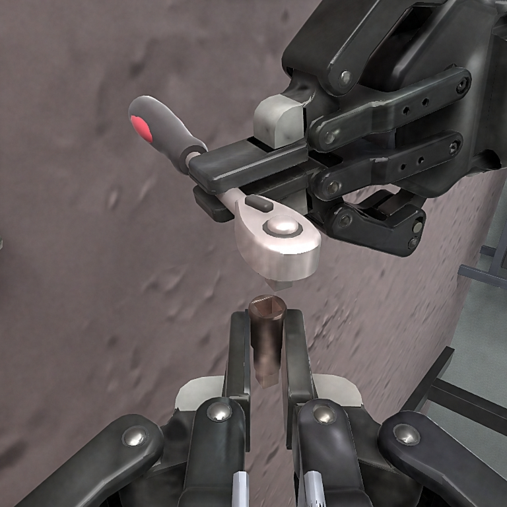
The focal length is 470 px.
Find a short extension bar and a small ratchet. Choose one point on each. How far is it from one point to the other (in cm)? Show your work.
Short extension bar: at (263, 323), depth ≈ 13.8 cm
Small ratchet: at (288, 246), depth ≈ 11.8 cm
Gap in the image plane ≈ 2.3 cm
Depth gap = 13.8 - 11.8 = 2.0 cm
Distance = √(gap in the image plane² + depth gap²) = √(2.3² + 2.0²) = 3.0 cm
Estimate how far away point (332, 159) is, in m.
0.193
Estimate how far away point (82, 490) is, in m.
0.091
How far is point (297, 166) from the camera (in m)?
0.170
